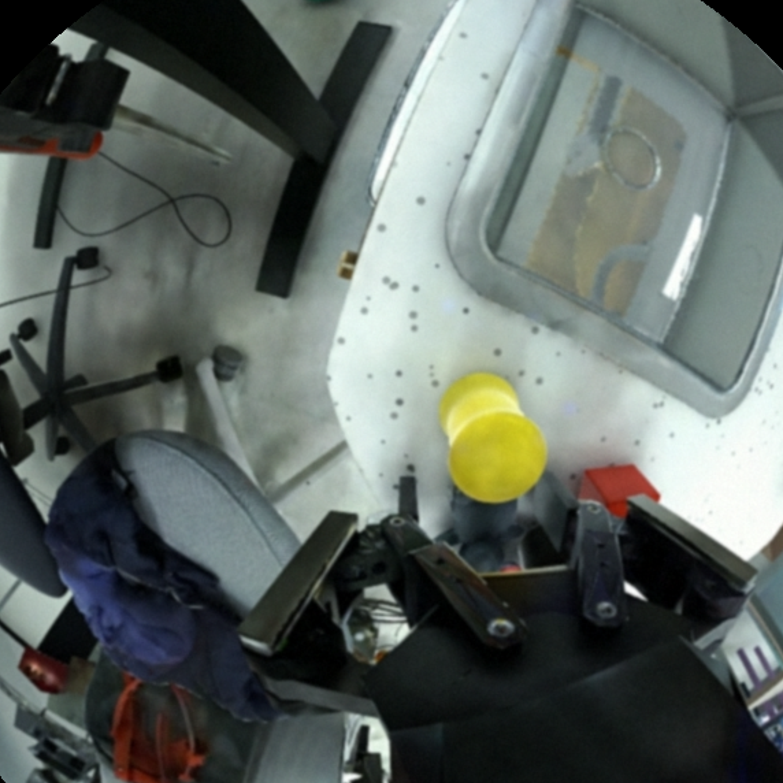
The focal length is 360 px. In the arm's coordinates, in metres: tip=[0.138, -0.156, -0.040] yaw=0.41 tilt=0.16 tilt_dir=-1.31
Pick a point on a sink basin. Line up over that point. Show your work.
Sink basin: at (602, 204)
Going straight down, the gripper lands at: (472, 477)
Gap right in the picture ≈ 0.085 m
Gap up in the picture ≈ 0.144 m
Picture right, in the arm's axes = (cos(yaw), sin(yaw)) = (cos(0.41), sin(0.41)) = (0.917, 0.399)
Picture up, in the arm's axes = (-sin(yaw), cos(yaw)) = (-0.399, 0.917)
Move = gap right × picture right + gap up × picture up = 0.085 × (0.917, 0.399) + 0.144 × (-0.399, 0.917) = (0.020, 0.166) m
Target = tip + move = (0.138, -0.156) + (0.020, 0.166) = (0.158, 0.010) m
Length of the move = √(0.020² + 0.166²) = 0.167 m
Lined up before the move (within 0.02 m)? 0.167 ≥ 0.02, so no
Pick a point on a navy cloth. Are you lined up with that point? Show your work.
Navy cloth: at (216, 646)
Going straight down, the gripper lands at: (472, 477)
Gap right in the picture ≈ -0.291 m
Gap up in the picture ≈ -0.312 m
Picture right, in the arm's axes = (cos(yaw), sin(yaw)) = (cos(0.41), sin(0.41)) = (0.917, 0.399)
Picture up, in the arm's axes = (-sin(yaw), cos(yaw)) = (-0.399, 0.917)
Move = gap right × picture right + gap up × picture up = -0.291 × (0.917, 0.399) + (-0.312) × (-0.399, 0.917) = (-0.142, -0.402) m
Target = tip + move = (0.138, -0.156) + (-0.142, -0.402) = (-0.004, -0.558) m
Length of the move = √((-0.142)² + (-0.402)²) = 0.426 m
Lined up (within 0.02 m)? 0.426 ≥ 0.02, so no
